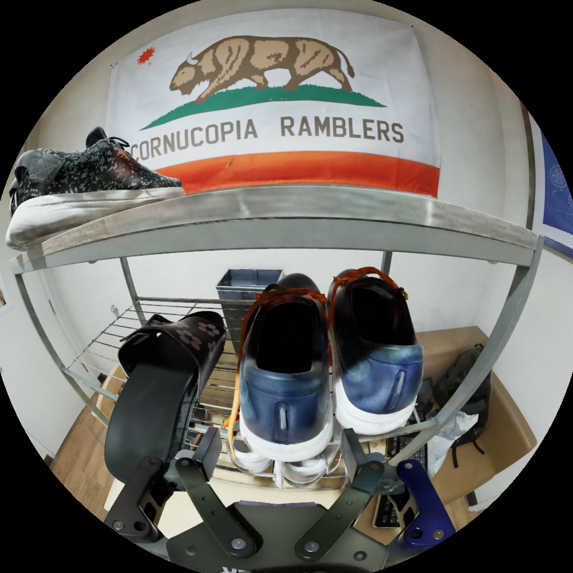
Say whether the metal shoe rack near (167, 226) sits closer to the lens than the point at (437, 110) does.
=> yep
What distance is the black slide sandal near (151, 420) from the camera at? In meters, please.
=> 0.146 m
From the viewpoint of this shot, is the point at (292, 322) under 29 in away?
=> yep
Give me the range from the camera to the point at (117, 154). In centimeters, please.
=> 14.6 cm
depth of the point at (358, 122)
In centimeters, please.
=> 50.6 cm
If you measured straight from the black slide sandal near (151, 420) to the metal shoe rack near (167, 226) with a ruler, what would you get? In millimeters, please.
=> 196 mm
